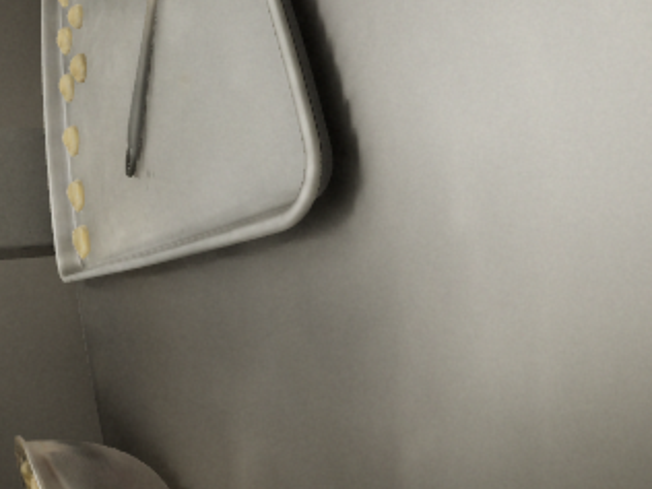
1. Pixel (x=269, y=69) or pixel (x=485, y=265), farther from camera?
Pixel (x=269, y=69) lies farther out.
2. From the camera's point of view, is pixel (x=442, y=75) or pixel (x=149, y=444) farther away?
Pixel (x=149, y=444) is more distant.
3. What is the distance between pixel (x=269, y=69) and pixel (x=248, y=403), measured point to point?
The distance is about 8.1 in.
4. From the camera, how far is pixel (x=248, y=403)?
Close to 11.1 in.
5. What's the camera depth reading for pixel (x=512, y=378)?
Approximately 6.5 in.
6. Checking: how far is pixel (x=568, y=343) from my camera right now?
5.9 in from the camera.
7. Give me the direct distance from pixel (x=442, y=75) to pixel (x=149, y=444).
16.5 in
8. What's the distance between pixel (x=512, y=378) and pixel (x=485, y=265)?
approx 1.8 in
